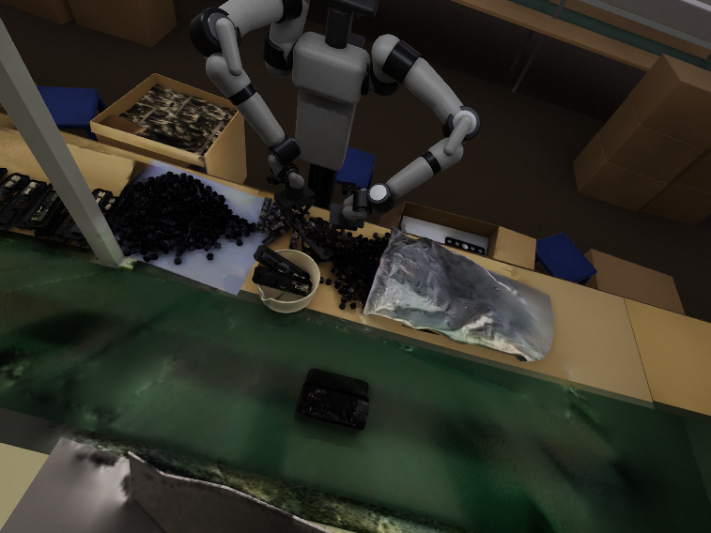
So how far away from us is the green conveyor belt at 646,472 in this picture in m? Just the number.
1.046

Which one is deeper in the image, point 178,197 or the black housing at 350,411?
point 178,197

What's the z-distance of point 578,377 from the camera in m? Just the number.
1.173

